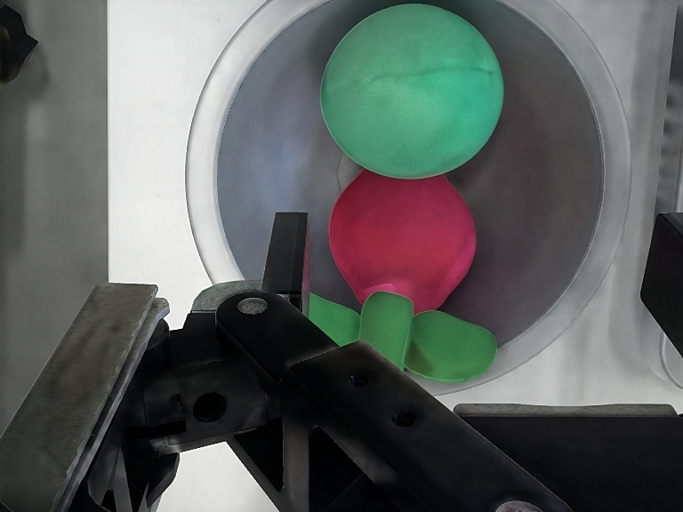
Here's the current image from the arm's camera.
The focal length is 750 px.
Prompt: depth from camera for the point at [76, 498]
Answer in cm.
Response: It's about 8.1 cm away.

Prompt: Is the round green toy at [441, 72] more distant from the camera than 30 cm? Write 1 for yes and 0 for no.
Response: 0

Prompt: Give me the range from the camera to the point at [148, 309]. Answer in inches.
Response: Approximately 4.3 in.

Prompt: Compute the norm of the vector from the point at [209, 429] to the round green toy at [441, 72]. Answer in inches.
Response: I'd say 6.9 in.

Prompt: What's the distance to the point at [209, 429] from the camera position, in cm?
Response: 11.8 cm, roughly.

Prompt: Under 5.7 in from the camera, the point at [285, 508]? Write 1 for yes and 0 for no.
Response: 1

